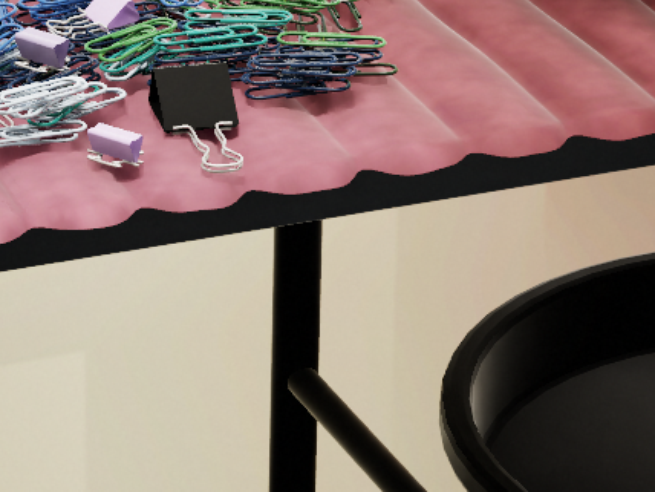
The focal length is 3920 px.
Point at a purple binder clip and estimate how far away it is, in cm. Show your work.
Position in the image: (129, 143)
Opposite edges: (88, 140), (143, 154)
Span in the image = sqrt((143 - 88)**2 + (154 - 140)**2) = 57 px
Physical span ~ 1.4 cm
Depth = focal length * physical span / span in the image = 3920 * 1.4 / 57 = 96.3 cm
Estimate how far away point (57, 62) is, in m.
1.023
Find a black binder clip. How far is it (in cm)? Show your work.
Position in the image: (190, 108)
Opposite edges: (159, 124), (237, 115)
Span in the image = sqrt((237 - 159)**2 + (124 - 115)**2) = 79 px
Physical span ~ 2.0 cm
Depth = focal length * physical span / span in the image = 3920 * 2.0 / 79 = 99.2 cm
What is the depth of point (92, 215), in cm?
97.3
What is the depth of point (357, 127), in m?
1.022
